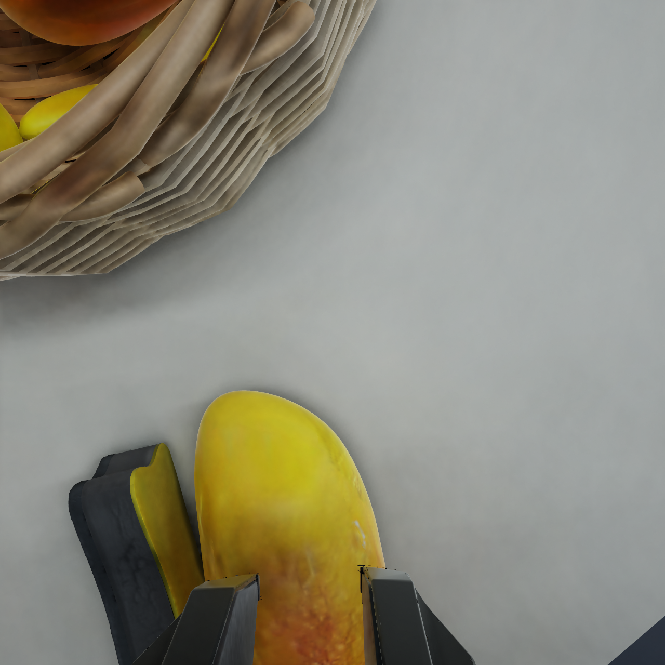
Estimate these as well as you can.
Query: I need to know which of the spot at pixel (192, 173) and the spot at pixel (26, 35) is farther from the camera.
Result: The spot at pixel (26, 35)
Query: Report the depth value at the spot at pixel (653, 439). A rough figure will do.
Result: About 8 in
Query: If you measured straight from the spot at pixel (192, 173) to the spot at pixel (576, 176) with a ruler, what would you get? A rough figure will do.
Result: About 5 in
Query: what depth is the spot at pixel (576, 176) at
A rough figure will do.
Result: About 7 in
